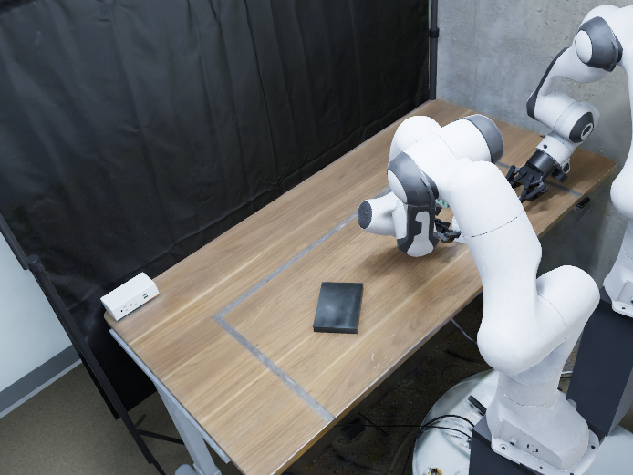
Checking: how far is the spot at pixel 29,90 from my camera right now in feet? No need to be exact.
About 4 feet
Between the spot at pixel 262,207 and the small white box at 123,300, what's closest to the camera?
The small white box at 123,300
How far from the camera would you say the black box lid at 347,304 is in feet? No need to be exact.
About 5 feet
